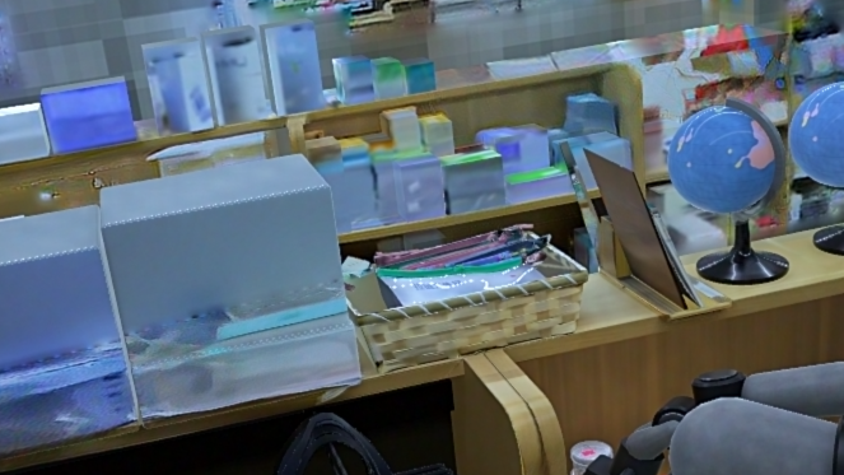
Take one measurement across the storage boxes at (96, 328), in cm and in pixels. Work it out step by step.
Physical span ≈ 29.3 cm
Endpoints: (71, 208), (119, 435)
Apparent span = √((119 − 71)² + (435 − 208)²) = 232 px
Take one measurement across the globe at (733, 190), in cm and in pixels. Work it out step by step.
Physical span ≈ 13.0 cm
Endpoints: (678, 192), (780, 190)
Apparent span = √((780 − 678)² + (192 − 190)²) = 102 px
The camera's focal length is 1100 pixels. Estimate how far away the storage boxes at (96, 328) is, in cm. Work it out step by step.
Distance = focal length × physical span ÷ apparent span = 1100 × 29.3 ÷ 232 = 138.9 cm
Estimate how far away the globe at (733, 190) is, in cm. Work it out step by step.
Distance = focal length × physical span ÷ apparent span = 1100 × 13.0 ÷ 102 = 140.2 cm
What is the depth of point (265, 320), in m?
1.322
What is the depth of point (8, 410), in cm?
127.7
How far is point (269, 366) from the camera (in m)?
1.332
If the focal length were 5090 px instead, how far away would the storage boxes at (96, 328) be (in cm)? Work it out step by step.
Distance = focal length × physical span ÷ apparent span = 5090 × 29.3 ÷ 232 = 642.8 cm
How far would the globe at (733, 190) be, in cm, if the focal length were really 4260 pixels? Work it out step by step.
Distance = focal length × physical span ÷ apparent span = 4260 × 13.0 ÷ 102 = 542.9 cm
